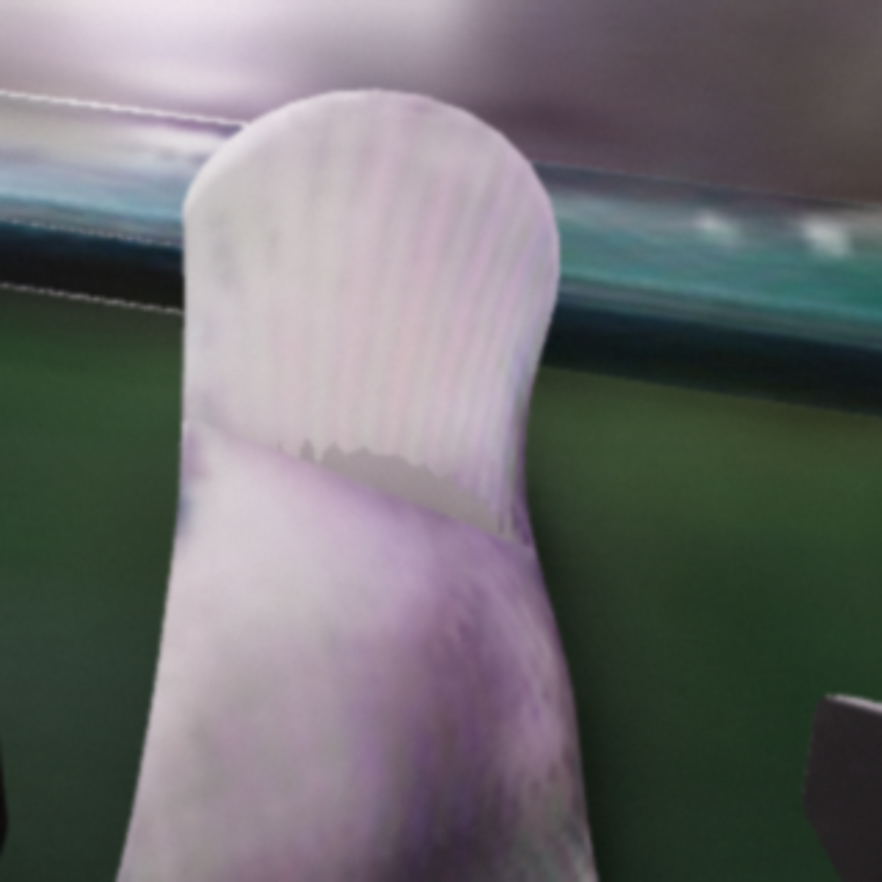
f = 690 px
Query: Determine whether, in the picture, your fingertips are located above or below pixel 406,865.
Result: Above
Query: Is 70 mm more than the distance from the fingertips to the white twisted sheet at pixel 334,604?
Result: Yes
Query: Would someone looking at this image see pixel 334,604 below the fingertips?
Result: No
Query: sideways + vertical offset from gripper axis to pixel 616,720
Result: Right 57 mm, then down 49 mm
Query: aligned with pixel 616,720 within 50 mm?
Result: No
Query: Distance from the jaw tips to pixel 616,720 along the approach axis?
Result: 82 mm
